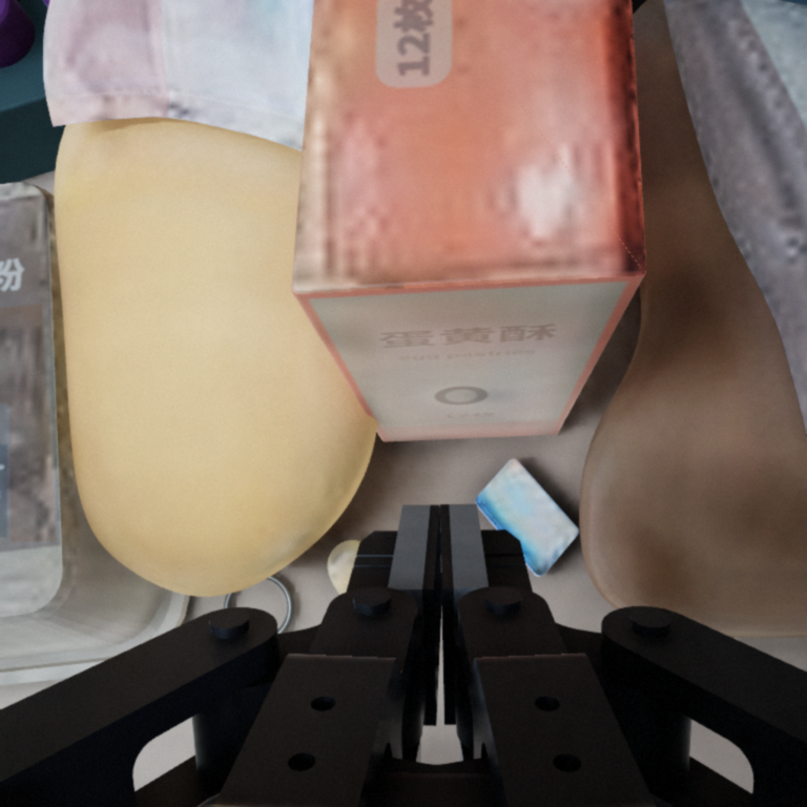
Distance of the orange box at (459, 112) from the lens, in cm?
Answer: about 16.3 cm
Distance of the point at (179, 434) from the lens, in cm?
Answer: about 24.3 cm
Distance of the point at (760, 273) from the lens, in cm?
Answer: about 23.0 cm
Distance of the point at (56, 550) from the lens, in cm?
Answer: about 26.2 cm
